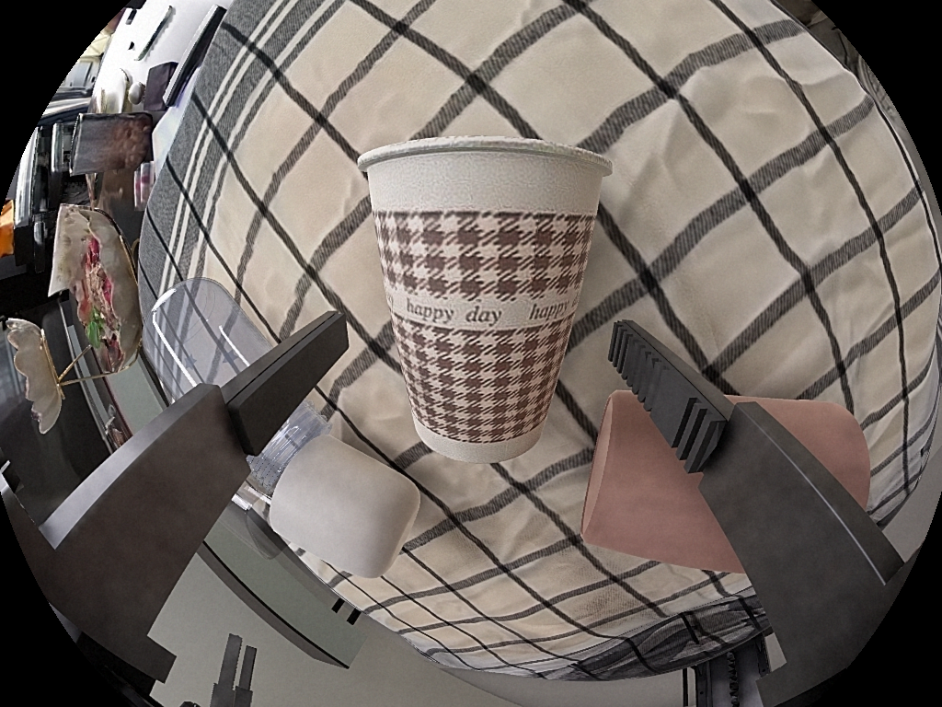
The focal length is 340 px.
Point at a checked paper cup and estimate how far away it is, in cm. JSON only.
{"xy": [516, 204], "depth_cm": 6.5}
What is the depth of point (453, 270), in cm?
7.3
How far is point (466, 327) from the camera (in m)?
0.080
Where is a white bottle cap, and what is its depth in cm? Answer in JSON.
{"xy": [327, 485], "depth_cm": 14.2}
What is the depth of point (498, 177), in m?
0.062
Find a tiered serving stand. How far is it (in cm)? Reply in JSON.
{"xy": [103, 259], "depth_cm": 23.5}
